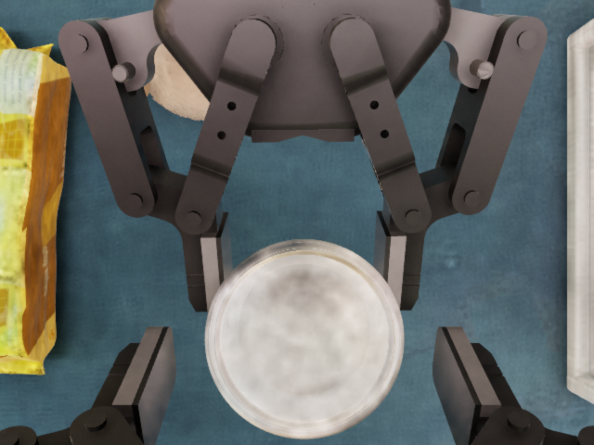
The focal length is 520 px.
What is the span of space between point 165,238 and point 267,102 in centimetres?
18.4

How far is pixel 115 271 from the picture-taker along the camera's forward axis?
1.035ft

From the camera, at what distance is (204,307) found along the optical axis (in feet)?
0.60

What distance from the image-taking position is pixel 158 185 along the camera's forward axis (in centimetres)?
16.6

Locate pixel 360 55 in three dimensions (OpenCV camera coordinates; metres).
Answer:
(0.017, -0.045, 0.138)

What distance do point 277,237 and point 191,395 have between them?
0.357 feet

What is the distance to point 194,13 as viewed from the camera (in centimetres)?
14.2

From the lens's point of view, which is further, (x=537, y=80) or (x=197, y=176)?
(x=537, y=80)

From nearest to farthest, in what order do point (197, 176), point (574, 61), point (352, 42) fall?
point (352, 42) → point (197, 176) → point (574, 61)

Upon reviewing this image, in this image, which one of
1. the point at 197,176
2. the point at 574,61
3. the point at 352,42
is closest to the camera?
the point at 352,42

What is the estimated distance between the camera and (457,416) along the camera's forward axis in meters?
0.15

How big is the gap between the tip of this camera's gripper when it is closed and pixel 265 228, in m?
0.15

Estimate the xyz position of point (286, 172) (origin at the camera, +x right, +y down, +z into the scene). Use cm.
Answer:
(-0.6, -3.0, 31.6)

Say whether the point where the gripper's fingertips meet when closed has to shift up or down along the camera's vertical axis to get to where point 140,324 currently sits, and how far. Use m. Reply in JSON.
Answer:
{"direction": "down", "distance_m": 0.023}

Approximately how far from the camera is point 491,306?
0.31 meters

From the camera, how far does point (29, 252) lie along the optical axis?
0.927 feet

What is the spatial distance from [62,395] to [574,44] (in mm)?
370

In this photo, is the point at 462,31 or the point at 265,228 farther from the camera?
the point at 265,228

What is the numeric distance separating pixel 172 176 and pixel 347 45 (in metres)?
0.07

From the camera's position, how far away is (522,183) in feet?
1.03

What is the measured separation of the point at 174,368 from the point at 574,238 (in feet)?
0.81

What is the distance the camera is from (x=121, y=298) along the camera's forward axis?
315mm

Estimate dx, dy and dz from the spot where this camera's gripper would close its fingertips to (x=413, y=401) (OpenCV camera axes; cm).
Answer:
(6.8, 7.0, 13.9)

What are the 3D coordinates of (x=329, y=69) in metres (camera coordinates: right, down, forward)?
(0.009, -0.044, 0.148)

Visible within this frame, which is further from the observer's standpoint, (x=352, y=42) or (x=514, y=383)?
(x=514, y=383)

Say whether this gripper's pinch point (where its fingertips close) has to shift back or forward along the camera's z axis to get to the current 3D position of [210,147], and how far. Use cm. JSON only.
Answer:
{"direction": "back", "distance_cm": 2.4}

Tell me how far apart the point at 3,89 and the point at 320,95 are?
206mm
